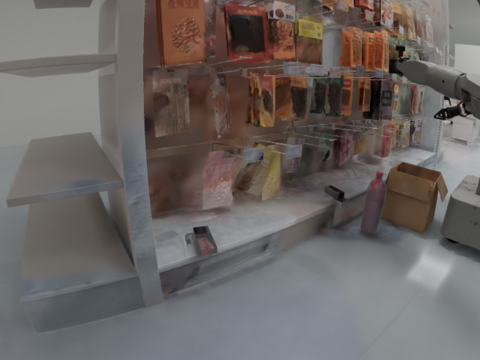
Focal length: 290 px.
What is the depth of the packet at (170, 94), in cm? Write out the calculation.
Physical size ≈ 21.4 cm
Edges: (169, 69), (172, 133)
Size in the image = √((172 - 169)² + (133 - 69)²) = 64 px
Distance from the camera = focal length · physical size / size in the image = 290 · 21.4 / 64 = 97.0 cm
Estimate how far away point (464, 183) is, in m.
1.142
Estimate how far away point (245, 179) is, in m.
1.129
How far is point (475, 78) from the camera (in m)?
0.644
